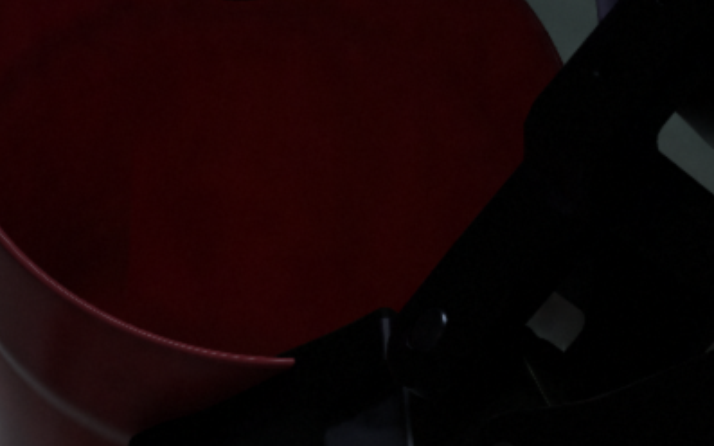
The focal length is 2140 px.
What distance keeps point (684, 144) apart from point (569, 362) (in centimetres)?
17.9

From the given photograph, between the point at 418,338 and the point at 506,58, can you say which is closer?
the point at 418,338

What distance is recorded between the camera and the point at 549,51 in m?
0.254

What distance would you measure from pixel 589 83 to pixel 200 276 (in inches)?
4.96

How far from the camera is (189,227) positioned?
310 millimetres

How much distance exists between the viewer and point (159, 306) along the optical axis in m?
0.322

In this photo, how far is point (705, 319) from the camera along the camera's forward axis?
0.216 m

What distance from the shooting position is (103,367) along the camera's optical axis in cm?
22.8

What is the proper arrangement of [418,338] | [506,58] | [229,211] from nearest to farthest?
1. [418,338]
2. [506,58]
3. [229,211]

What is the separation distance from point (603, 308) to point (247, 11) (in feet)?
0.263

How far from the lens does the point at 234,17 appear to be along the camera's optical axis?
0.282m

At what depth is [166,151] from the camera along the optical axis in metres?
0.297

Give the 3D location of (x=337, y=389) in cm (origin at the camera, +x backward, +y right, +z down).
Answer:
(-21.6, -0.2, 1.7)

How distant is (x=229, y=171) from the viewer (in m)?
0.302

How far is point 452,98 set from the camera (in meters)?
0.277

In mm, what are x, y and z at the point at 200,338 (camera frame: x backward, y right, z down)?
(-330, -24, 18)

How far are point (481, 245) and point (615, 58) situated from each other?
22 mm

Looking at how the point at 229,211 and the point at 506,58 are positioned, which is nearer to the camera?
the point at 506,58

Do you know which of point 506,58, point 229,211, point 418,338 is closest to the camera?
point 418,338

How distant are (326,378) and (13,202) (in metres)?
0.077

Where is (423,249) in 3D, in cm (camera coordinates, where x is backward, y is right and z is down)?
(-29.1, 0.9, 0.4)
